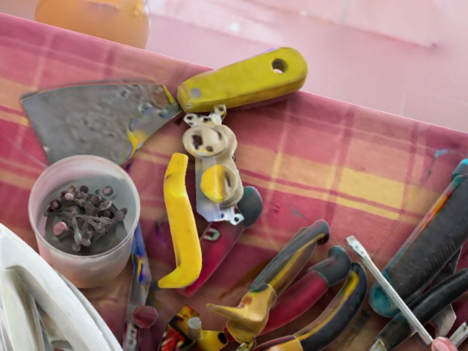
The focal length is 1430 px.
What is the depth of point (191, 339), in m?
0.898
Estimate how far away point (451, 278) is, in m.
0.943
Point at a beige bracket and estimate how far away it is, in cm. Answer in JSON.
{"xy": [213, 141], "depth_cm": 96.7}
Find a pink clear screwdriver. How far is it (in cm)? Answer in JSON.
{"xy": [438, 346], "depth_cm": 89.6}
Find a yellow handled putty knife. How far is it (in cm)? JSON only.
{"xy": [90, 125], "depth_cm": 97.9}
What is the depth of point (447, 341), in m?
0.897
